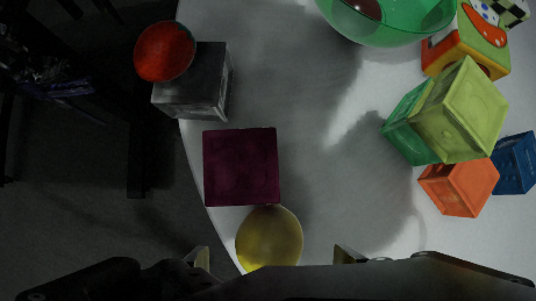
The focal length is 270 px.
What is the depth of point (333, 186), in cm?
23.8
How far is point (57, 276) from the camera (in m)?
0.915
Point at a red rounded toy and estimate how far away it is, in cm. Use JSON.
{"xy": [165, 58], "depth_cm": 16.5}
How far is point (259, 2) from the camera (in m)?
0.267
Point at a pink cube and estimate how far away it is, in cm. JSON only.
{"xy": [249, 163], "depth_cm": 18.9}
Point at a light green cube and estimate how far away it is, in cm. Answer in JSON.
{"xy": [471, 110], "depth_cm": 14.1}
